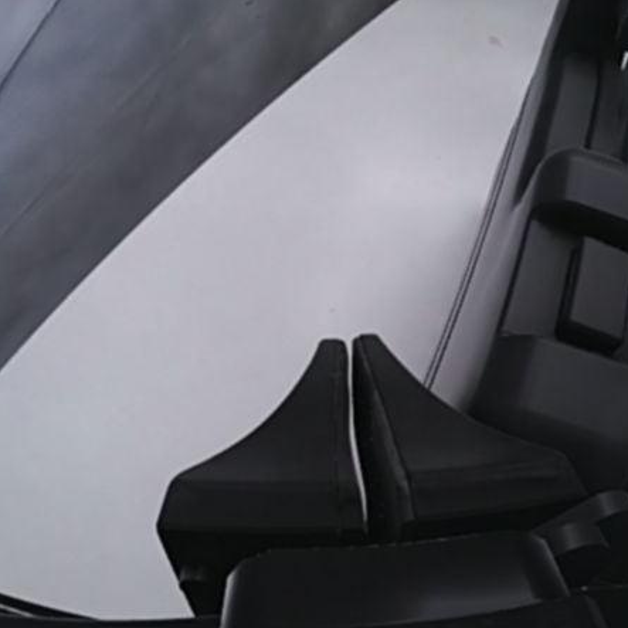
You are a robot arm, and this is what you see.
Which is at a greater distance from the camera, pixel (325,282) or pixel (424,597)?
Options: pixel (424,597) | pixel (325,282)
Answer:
pixel (325,282)
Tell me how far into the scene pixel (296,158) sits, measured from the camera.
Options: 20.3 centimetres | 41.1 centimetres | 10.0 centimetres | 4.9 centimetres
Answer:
41.1 centimetres
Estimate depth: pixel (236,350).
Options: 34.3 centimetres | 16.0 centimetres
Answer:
34.3 centimetres
